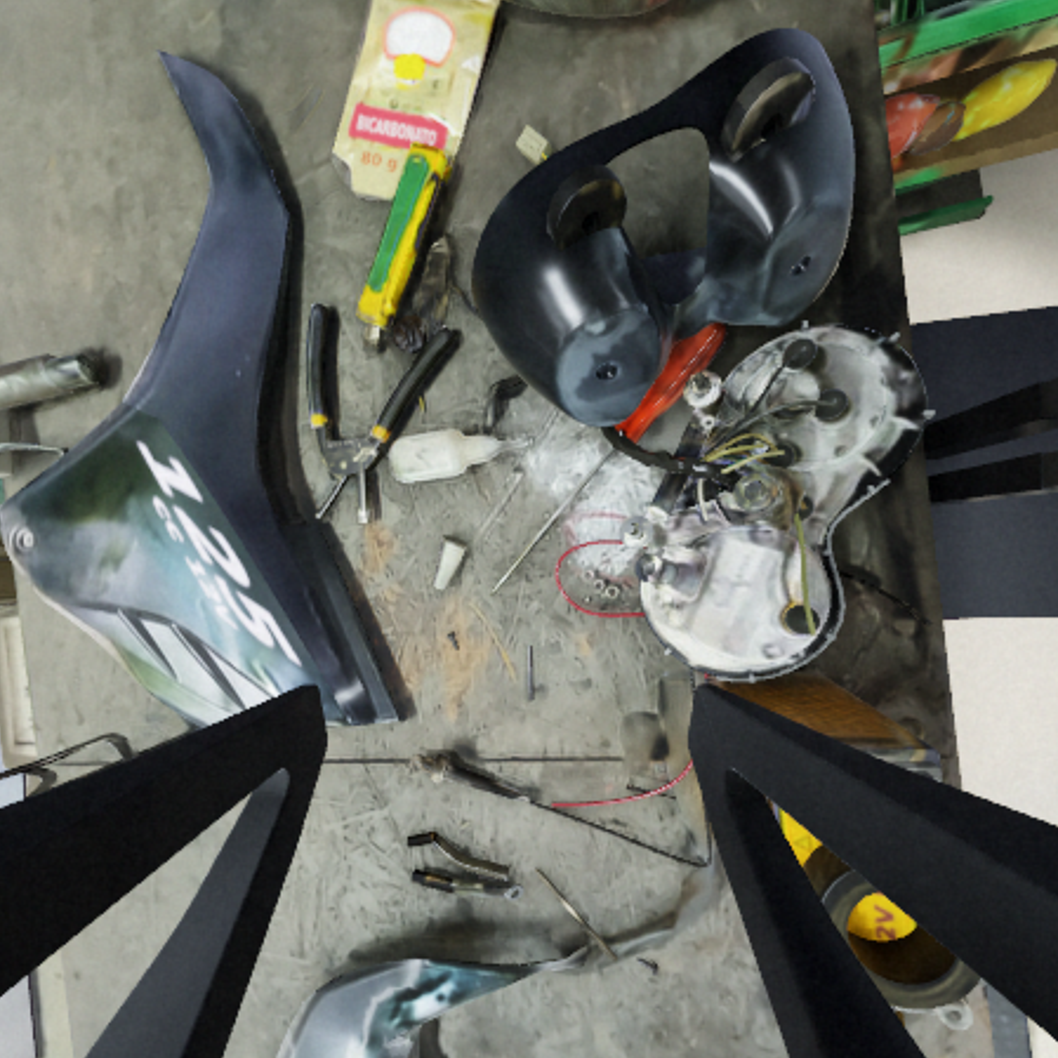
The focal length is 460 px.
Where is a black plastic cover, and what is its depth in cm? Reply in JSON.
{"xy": [785, 100], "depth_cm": 19.4}
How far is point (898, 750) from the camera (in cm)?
19.1
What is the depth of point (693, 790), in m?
0.33
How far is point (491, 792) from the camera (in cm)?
35.0
